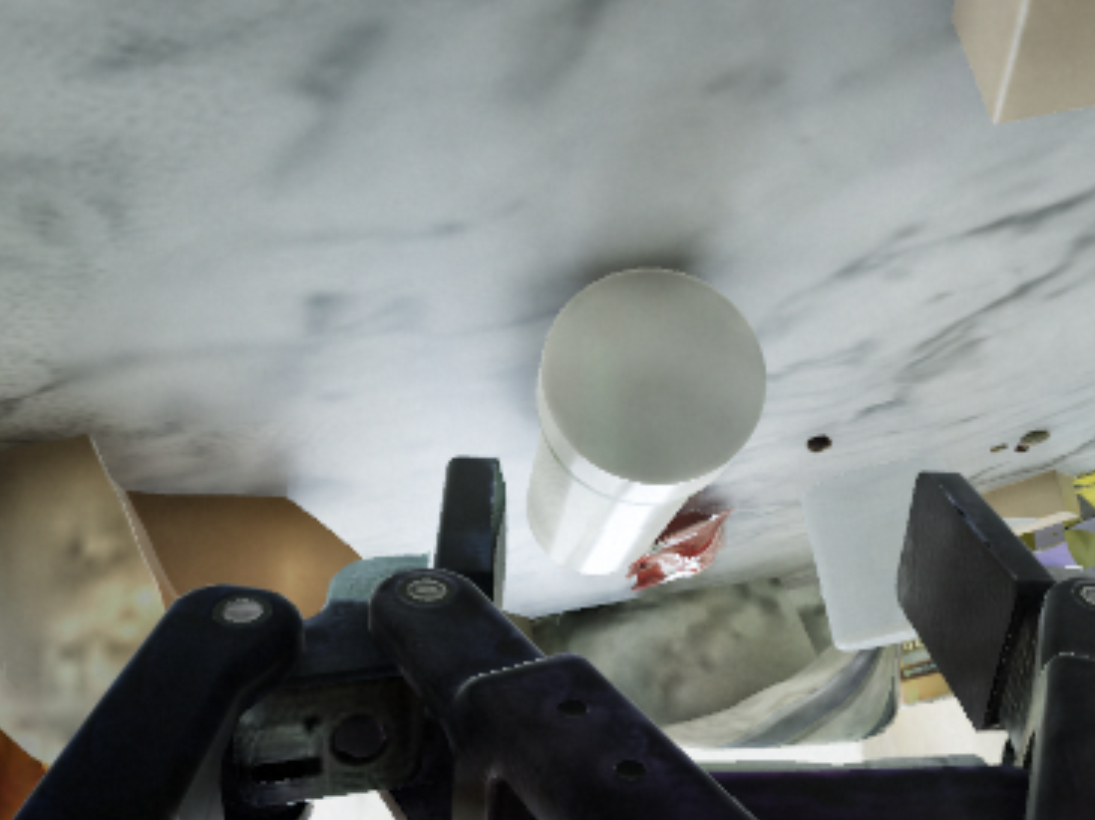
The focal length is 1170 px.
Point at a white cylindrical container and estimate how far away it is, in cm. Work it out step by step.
Location: (578, 525)
Edges: (527, 488), (652, 541)
Size in the image = √((652 − 527)² + (541 − 488)²) = 136 px
Real size ≈ 2.6 cm
Depth = focal length × real size ÷ size in the image = 1170 × 2.6 ÷ 136 = 22.4 cm
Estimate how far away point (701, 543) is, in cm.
34.0
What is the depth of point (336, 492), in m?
0.26
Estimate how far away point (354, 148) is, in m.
0.13
